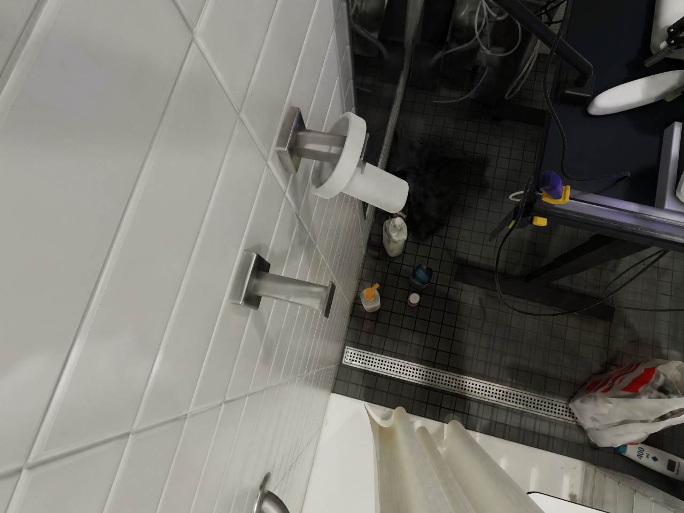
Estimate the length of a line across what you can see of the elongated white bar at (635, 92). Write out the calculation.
True size ≈ 4.8 cm
Endpoints: (632, 81), (640, 106)
Apparent size = √((640 − 632)² + (106 − 81)²) = 26 px
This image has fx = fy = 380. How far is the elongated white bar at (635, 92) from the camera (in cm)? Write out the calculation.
Distance = focal length × true size ÷ apparent size = 380 × 4.8 ÷ 26 = 70.2 cm
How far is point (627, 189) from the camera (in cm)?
67.4
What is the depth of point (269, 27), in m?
0.31
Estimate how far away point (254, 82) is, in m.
0.30
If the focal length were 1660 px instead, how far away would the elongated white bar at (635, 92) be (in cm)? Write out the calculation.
Distance = focal length × true size ÷ apparent size = 1660 × 4.8 ÷ 26 = 306.5 cm
